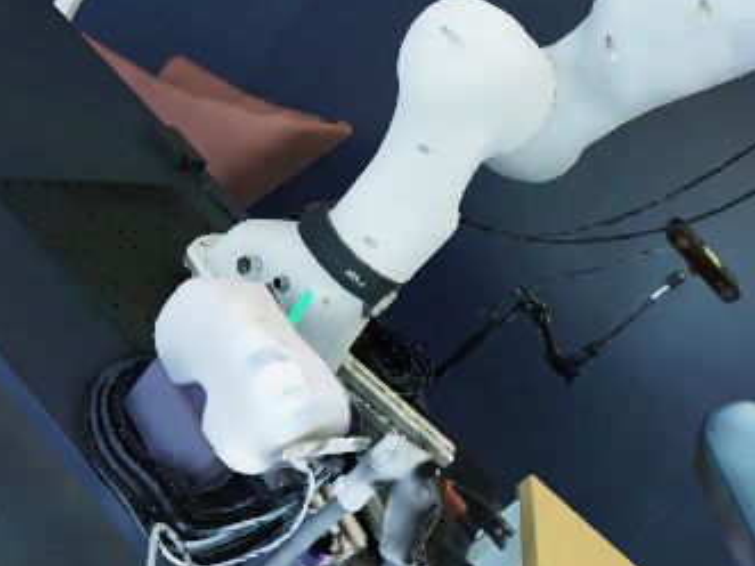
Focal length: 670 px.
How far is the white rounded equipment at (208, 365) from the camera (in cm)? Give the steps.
True span ≈ 16.9 cm
Edges: (165, 306), (282, 467)
Apparent span = √((282 − 165)² + (467 − 306)²) = 199 px
Distance from the camera = focal length × true span ÷ apparent span = 670 × 16.9 ÷ 199 = 56.9 cm
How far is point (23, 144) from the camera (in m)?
0.798
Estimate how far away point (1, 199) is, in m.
0.692
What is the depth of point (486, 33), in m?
0.528
